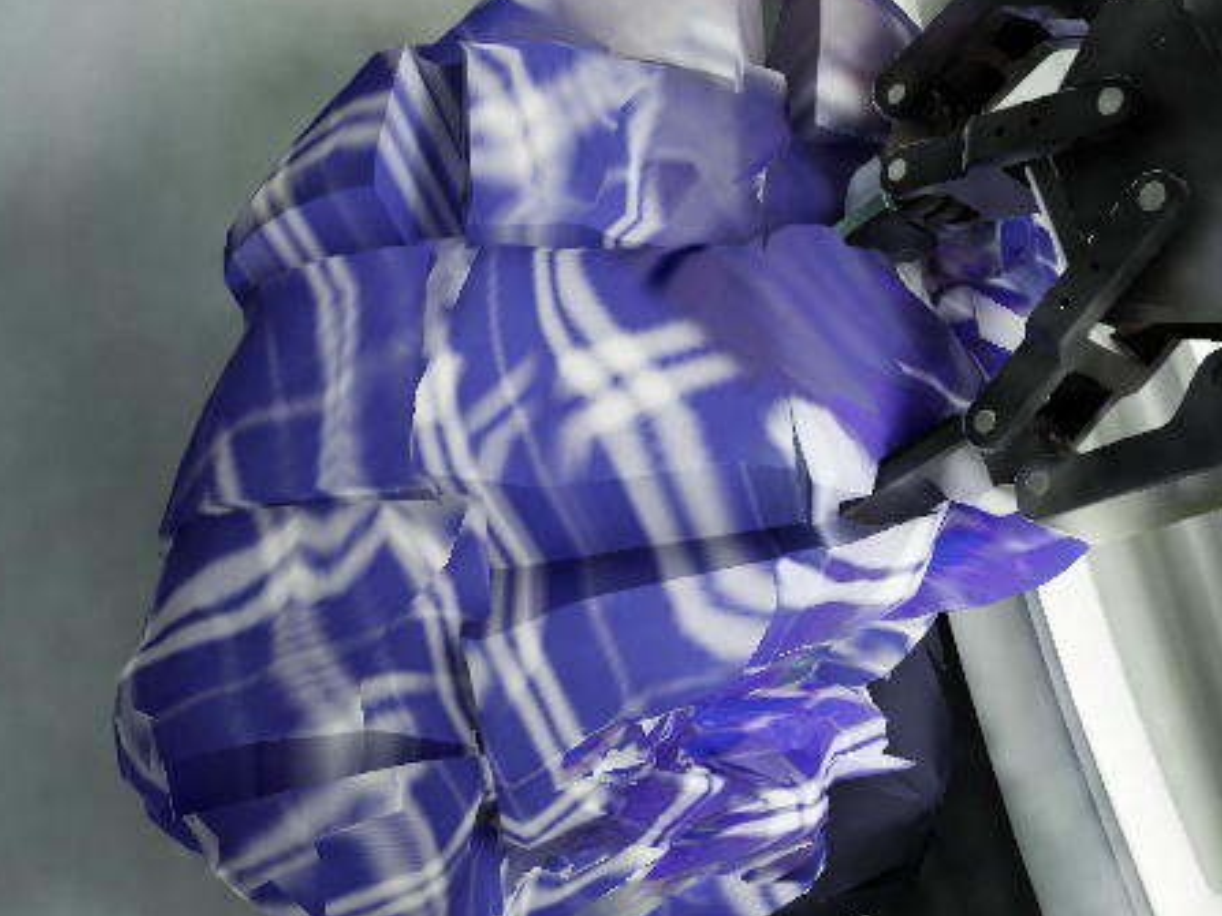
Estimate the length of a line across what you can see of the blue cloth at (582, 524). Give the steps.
Real size ≈ 20.3 cm
Endpoints: (230, 227), (877, 773)
Size in pixels = √((877 − 230)² + (773 − 227)²) = 847 px
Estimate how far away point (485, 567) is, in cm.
33.4
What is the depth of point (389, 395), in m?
0.339
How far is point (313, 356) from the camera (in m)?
0.344
